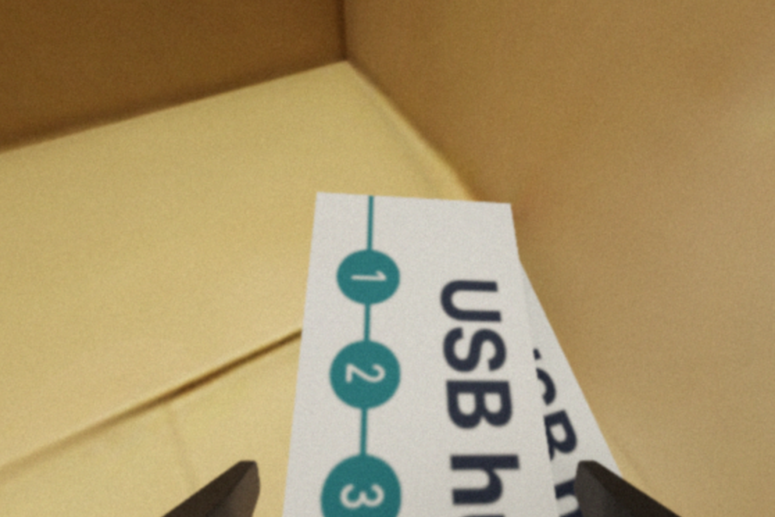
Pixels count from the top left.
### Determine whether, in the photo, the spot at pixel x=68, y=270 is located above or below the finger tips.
In the photo, the spot at pixel x=68, y=270 is above the finger tips.

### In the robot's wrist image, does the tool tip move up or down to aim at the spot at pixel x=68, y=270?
It has to go up to point at the spot at pixel x=68, y=270.

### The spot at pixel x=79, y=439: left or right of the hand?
Left, no doubt.

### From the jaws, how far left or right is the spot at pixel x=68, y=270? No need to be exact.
From here, 6 inches to the left.

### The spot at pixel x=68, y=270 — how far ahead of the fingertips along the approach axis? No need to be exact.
Close to 3 inches.

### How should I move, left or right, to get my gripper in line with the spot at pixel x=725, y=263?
From what I can see, right.

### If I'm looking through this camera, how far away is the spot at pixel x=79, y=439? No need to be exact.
It's about 5 inches away.

